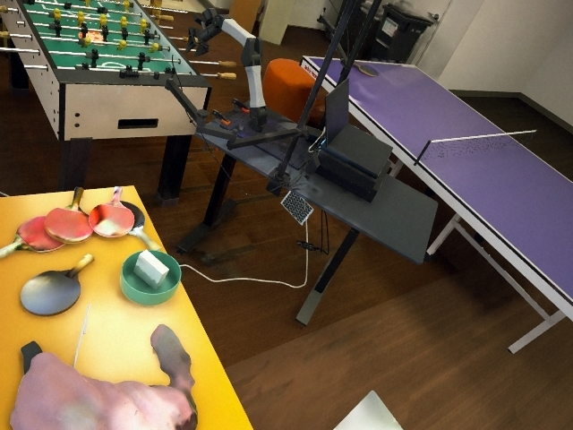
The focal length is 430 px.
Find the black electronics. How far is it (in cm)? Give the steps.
Pixel: (373, 156)
Opposite edges: (325, 98), (376, 179)
Apparent size = √((376 - 325)² + (179 - 98)²) = 96 px
Actual size ≈ 42.8 cm
Distance from the camera = focal length × actual size / apparent size = 430 × 42.8 / 96 = 191.7 cm
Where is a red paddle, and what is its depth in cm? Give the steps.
Pixel: (74, 228)
Opposite edges: (44, 222), (85, 213)
Apparent size = √((85 - 44)² + (222 - 213)²) = 42 px
Actual size ≈ 13.3 cm
Distance from the camera = focal length × actual size / apparent size = 430 × 13.3 / 42 = 136.2 cm
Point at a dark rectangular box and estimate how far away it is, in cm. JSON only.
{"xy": [346, 172], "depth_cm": 201.3}
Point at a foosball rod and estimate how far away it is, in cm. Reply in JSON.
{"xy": [158, 47], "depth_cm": 248.2}
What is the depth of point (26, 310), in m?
1.160
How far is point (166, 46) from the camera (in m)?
2.575
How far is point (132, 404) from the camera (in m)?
0.994
